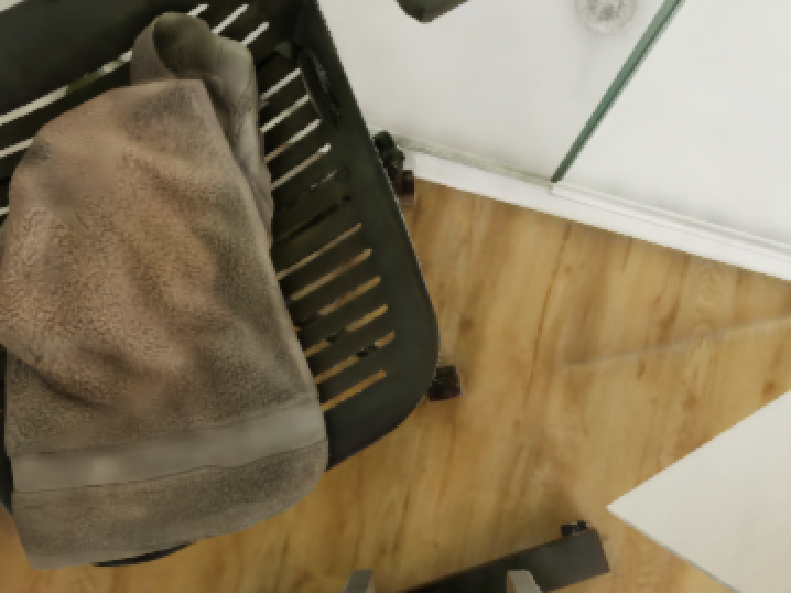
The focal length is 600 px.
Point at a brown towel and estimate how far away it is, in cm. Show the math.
Position in the image: (181, 384)
Edge pixels: (101, 94), (181, 544)
Span in the image = √((181 - 101)² + (544 - 94)²) = 457 px
Physical span ≈ 36.6 cm
Depth = focal length × physical span / span in the image = 600 × 36.6 / 457 = 48.1 cm
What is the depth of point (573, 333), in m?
1.024
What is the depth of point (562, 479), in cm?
101.4
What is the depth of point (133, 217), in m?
0.469
